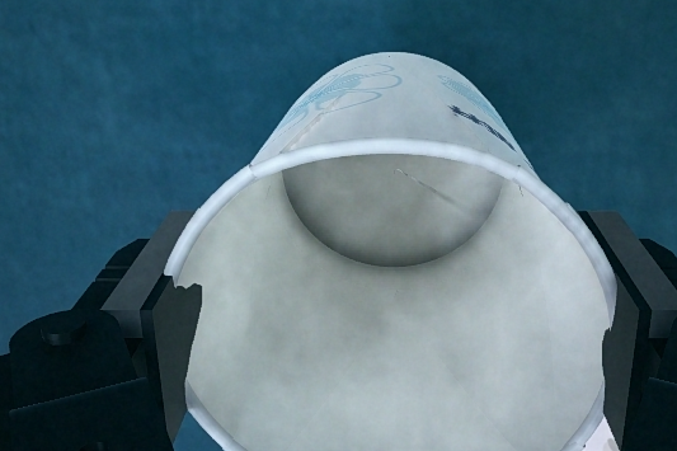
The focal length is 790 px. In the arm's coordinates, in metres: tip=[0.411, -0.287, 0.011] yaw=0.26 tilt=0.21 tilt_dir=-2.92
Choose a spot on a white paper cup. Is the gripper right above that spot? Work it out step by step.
White paper cup: at (459, 277)
Spot straight below the gripper: (439, 168)
Offset right in the picture: about 0.006 m
Offset up in the picture: about -0.022 m
Picture right, in the arm's axes = (cos(yaw), sin(yaw)) = (cos(0.26), sin(0.26)) = (0.966, 0.257)
Picture up, in the arm's axes = (-sin(yaw), cos(yaw)) = (-0.257, 0.966)
Move = offset right * picture right + offset up * picture up = 0.006 * (0.966, 0.257) + (-0.022) * (-0.257, 0.966) = (0.011, -0.020) m
Goal = tip + move = (0.411, -0.287) + (0.011, -0.020) = (0.422, -0.307) m
Distance to move = sqrt(0.011^2 + (-0.020)^2) = 0.023 m
Lined up (within 0.02 m)? 0.023 >= 0.02, so no
